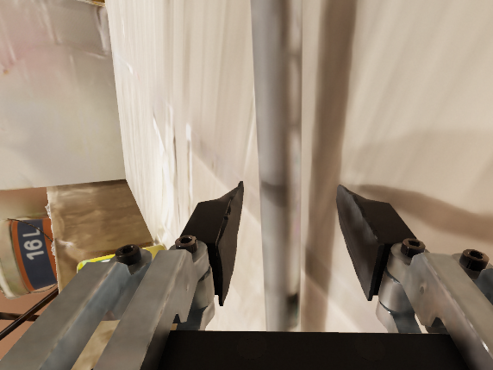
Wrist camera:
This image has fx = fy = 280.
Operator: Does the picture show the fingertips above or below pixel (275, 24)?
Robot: Below.
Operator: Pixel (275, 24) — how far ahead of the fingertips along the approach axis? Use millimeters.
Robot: Approx. 8 mm.
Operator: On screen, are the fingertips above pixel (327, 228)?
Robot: Yes.
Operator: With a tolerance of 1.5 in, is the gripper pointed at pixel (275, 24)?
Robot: No.
